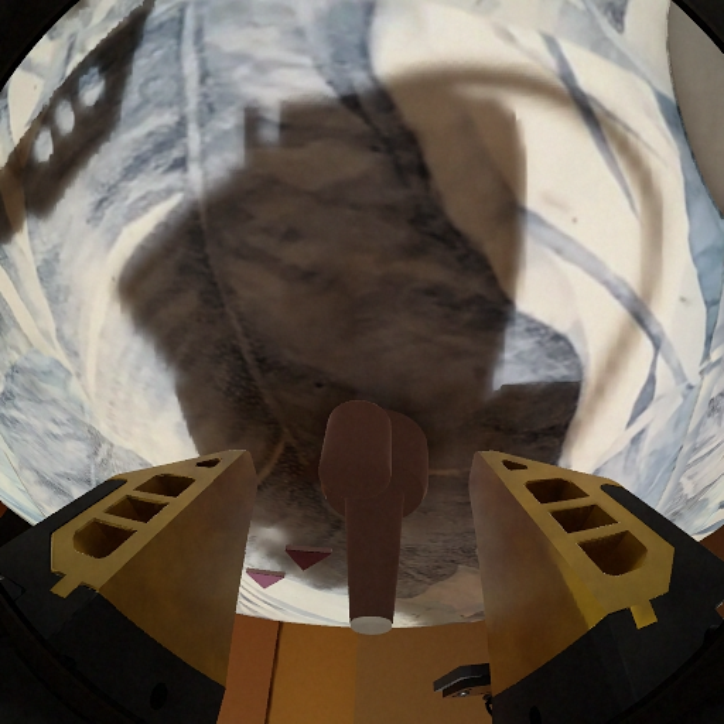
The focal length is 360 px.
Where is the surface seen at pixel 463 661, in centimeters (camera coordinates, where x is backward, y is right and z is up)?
(-60.9, 23.0, -68.1)

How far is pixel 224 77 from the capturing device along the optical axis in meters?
0.06

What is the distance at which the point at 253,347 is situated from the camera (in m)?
0.09

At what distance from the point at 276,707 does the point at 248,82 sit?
2.654ft

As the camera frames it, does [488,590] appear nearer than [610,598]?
No

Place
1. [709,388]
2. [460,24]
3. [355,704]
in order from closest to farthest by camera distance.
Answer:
[460,24]
[709,388]
[355,704]

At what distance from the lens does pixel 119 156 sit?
0.07 m

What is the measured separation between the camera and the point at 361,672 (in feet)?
1.81

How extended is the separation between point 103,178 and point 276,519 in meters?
0.13

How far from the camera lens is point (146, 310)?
0.09 m

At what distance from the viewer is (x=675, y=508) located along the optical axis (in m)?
0.13

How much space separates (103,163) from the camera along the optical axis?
68mm

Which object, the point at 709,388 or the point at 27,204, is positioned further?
the point at 709,388

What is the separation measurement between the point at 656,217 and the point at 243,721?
0.76 m

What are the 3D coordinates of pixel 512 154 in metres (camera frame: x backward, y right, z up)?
(-0.068, 0.034, 0.047)

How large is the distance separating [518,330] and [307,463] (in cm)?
7.6

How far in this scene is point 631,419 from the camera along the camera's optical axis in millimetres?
103
